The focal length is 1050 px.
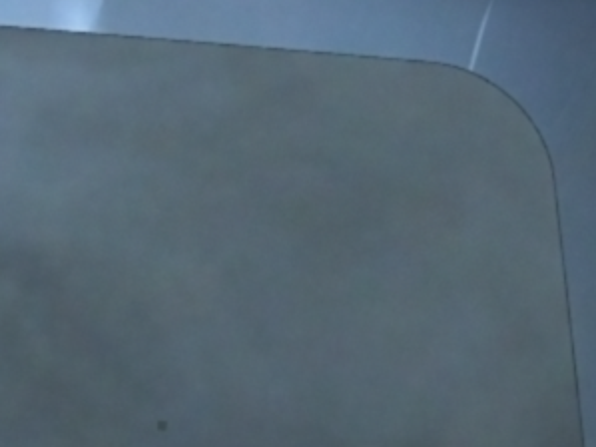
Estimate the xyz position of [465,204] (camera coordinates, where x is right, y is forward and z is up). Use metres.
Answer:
(0.016, 0.104, 0.002)

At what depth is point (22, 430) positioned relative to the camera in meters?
0.089

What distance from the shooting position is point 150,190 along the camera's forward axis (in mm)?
97

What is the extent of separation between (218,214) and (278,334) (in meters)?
0.013

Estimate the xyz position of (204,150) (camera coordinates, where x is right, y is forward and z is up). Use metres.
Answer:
(-0.009, 0.100, 0.007)

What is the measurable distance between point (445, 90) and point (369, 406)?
3.4cm

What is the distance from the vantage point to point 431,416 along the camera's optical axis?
9.5cm

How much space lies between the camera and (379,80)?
4.21 inches

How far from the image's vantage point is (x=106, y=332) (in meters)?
0.092

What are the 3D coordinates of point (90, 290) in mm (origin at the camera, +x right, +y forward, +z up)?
(-18, 92, -6)

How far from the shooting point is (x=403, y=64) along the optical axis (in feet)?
0.355

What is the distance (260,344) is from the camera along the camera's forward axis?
0.312 ft

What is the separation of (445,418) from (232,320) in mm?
21

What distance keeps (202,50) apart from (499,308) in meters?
0.038

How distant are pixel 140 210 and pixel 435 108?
32mm

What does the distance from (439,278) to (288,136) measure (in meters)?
0.020

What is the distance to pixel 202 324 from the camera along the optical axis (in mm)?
95

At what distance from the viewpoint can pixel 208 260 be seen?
9.7cm
